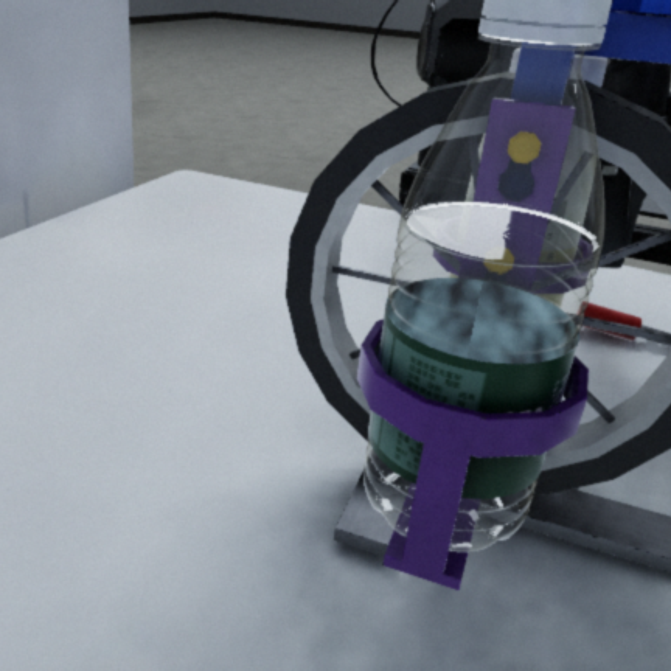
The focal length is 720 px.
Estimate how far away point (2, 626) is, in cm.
25.9
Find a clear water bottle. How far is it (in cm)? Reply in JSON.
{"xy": [493, 250], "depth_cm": 19.2}
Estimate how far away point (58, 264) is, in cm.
55.3
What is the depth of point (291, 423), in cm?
38.3
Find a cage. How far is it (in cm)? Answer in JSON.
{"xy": [445, 458], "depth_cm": 21.7}
